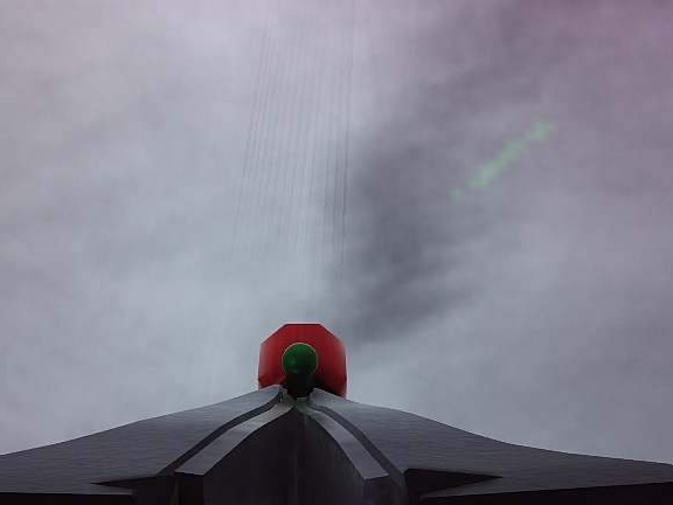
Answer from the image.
measured distance the spot at pixel column 48, row 468 to the pole at column 300, row 375 ... 0.061 meters.
measured depth of the pole at column 300, row 375 ... 0.126 meters.
the spot at pixel column 534, row 36 distance from lens ... 0.165 meters.
camera-to-spot at pixel column 48, row 468 distance ... 0.068 meters.
range delta the spot at pixel column 339, row 173 minus the spot at pixel column 549, row 493 ... 0.119 meters.
camera depth of the spot at pixel column 123, row 75 ... 0.167 meters.
